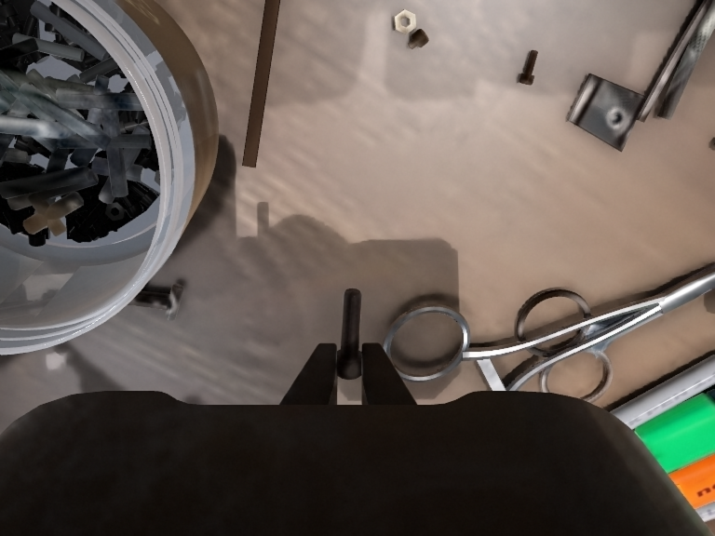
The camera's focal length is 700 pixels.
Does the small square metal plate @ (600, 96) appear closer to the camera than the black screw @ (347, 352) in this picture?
No.

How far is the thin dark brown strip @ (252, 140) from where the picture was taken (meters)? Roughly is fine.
It's about 0.24 m away.

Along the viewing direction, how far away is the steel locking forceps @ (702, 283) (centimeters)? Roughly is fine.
26 cm from the camera.

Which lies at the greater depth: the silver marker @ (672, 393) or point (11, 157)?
The silver marker @ (672, 393) sits farther back.

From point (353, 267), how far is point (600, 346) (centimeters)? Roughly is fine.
It comes to 10 cm.

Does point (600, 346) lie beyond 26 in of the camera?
No.

